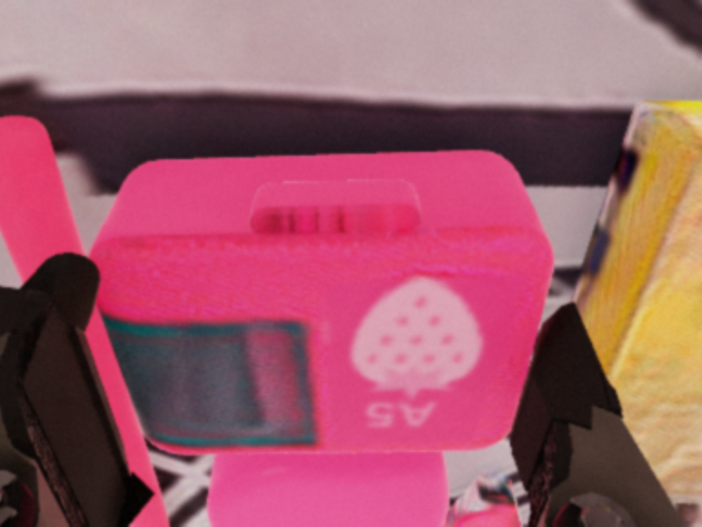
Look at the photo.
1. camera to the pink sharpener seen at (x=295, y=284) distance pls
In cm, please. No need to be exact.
11 cm from the camera.
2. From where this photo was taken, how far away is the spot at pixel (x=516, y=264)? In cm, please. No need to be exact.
Roughly 11 cm from the viewpoint.
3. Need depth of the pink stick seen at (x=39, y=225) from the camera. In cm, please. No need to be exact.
Maybe 13 cm.
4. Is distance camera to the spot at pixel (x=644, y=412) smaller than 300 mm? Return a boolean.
true
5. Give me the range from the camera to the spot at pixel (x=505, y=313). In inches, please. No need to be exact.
Approximately 5 in.
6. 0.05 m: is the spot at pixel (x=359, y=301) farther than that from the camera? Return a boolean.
true
